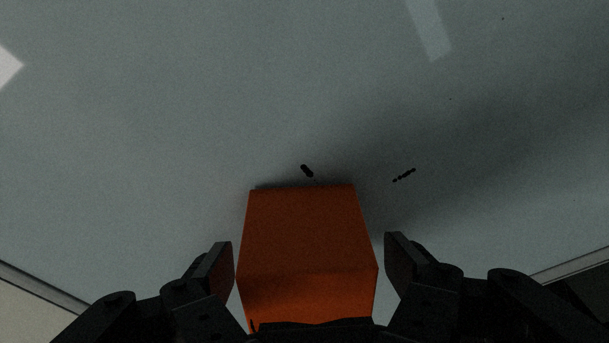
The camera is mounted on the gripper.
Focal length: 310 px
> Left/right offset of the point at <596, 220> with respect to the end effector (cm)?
That's 16.1 cm to the right.
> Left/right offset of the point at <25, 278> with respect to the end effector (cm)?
That's 15.9 cm to the left.
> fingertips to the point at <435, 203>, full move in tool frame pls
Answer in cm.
The gripper should go 6.5 cm to the right, 2.3 cm up and 0.9 cm forward.
